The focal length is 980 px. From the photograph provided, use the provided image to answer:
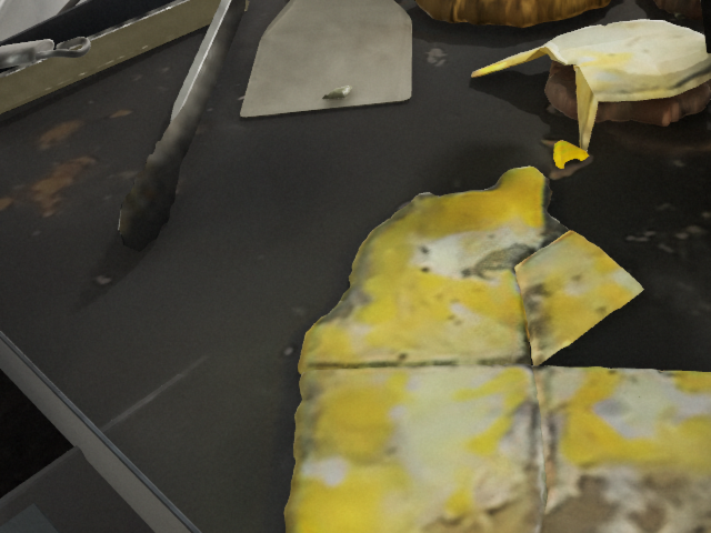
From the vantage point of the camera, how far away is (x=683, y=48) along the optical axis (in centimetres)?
54.4

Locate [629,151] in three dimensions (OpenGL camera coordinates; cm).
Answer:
(14.5, 6.1, -51.9)

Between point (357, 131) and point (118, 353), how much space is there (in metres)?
0.200

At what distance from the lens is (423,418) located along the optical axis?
40.0cm

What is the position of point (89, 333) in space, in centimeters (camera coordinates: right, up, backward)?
(-13.0, -3.3, -47.7)

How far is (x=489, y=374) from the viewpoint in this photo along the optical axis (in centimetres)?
41.1

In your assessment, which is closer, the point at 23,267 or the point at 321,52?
the point at 23,267

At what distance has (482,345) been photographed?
424 mm

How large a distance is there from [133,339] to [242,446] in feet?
0.308

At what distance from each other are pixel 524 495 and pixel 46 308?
26.5 cm

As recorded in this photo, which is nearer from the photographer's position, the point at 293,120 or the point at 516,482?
the point at 516,482

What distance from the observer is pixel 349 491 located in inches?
14.88

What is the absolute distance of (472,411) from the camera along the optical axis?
398 millimetres

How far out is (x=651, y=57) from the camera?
54.2cm

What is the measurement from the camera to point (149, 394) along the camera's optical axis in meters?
0.439

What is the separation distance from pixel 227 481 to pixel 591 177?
247 mm

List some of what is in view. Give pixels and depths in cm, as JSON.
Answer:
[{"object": "grey metal spatula", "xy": [347, 47], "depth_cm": 64.9}]

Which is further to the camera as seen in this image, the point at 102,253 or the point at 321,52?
the point at 321,52
